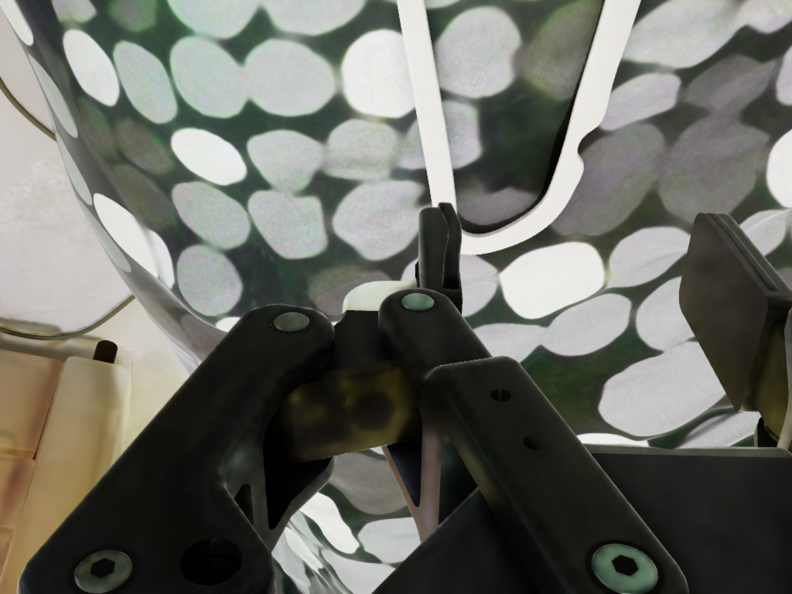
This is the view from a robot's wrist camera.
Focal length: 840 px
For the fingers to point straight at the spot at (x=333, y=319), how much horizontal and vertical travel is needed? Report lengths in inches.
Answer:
left: 3.0 inches and down: 6.7 inches
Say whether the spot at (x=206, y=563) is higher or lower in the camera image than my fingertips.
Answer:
lower
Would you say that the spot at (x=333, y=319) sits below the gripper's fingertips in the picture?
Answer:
yep
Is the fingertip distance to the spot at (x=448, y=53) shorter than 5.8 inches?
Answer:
nope
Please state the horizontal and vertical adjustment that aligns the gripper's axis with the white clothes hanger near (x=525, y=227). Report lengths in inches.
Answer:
right: 0.9 inches and down: 3.6 inches
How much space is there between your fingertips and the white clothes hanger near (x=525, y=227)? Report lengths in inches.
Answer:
approx. 9.3 inches
